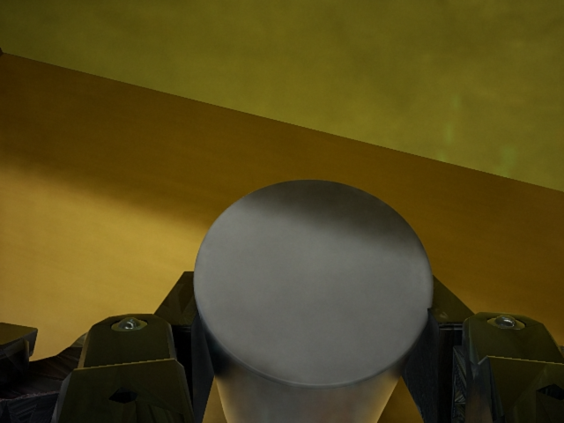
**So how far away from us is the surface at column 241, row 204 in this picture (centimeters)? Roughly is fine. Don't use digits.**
Eleven centimetres

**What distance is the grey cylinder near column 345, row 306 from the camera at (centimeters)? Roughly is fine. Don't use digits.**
Nine centimetres

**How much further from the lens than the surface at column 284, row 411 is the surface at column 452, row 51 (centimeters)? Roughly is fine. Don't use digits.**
Eight centimetres

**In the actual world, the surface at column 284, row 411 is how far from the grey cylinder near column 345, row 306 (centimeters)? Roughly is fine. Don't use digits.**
Two centimetres

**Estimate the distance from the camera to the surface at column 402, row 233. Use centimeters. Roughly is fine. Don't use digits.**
Ten centimetres

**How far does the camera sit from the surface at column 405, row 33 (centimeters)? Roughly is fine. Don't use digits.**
Seventeen centimetres

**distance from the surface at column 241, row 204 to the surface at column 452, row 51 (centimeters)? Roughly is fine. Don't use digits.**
Ten centimetres

